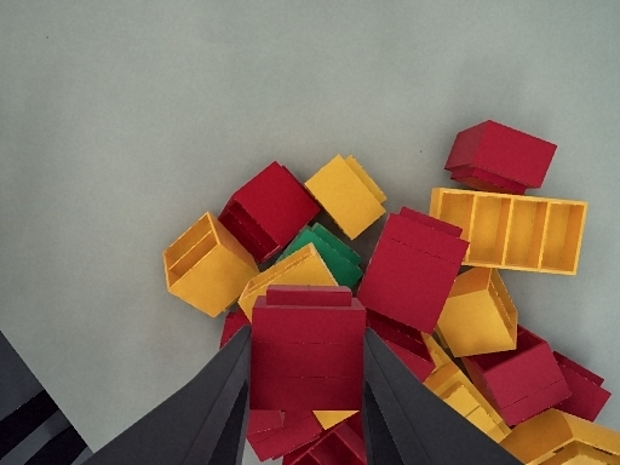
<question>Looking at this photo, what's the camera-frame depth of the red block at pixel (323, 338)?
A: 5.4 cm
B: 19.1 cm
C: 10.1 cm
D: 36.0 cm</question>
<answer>C</answer>
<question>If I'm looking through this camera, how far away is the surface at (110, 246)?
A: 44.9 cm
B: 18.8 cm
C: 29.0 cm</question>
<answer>B</answer>
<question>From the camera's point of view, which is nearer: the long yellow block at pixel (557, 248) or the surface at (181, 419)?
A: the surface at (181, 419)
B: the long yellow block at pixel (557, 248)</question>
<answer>A</answer>
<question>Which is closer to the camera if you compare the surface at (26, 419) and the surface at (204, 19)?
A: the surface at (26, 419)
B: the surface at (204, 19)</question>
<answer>B</answer>
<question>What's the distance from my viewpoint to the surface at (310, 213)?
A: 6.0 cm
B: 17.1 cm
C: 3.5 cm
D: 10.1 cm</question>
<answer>B</answer>
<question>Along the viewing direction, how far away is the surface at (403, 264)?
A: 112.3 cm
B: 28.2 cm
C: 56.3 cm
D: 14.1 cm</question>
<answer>D</answer>
